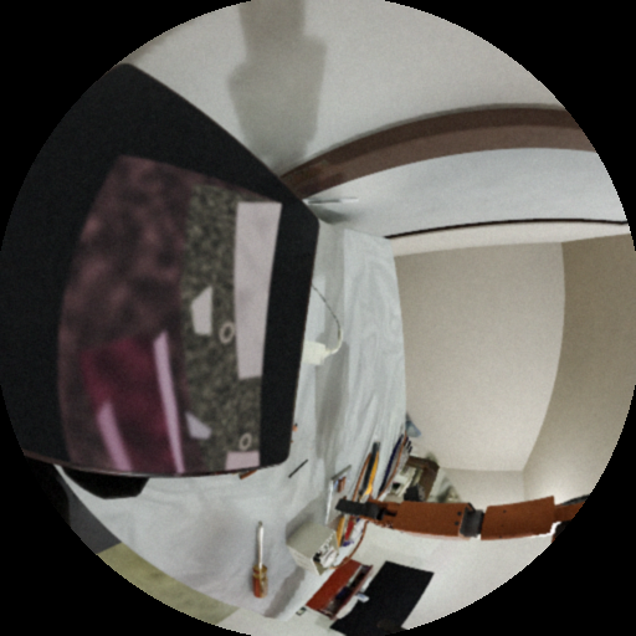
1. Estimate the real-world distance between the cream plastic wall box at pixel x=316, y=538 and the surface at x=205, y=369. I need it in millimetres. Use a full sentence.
The distance from the cream plastic wall box at pixel x=316, y=538 to the surface at x=205, y=369 is 324 mm.
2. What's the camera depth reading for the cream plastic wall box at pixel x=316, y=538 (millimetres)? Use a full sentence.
The distance from the camera to the cream plastic wall box at pixel x=316, y=538 is 206 mm.
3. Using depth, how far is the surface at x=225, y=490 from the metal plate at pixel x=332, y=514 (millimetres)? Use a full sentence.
The straight-line distance between the surface at x=225, y=490 and the metal plate at pixel x=332, y=514 is 258 mm.
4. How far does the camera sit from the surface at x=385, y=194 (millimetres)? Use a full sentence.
The z-distance from the camera to the surface at x=385, y=194 is 431 mm.
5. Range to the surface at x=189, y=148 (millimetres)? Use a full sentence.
The z-distance from the camera to the surface at x=189, y=148 is 62 mm.
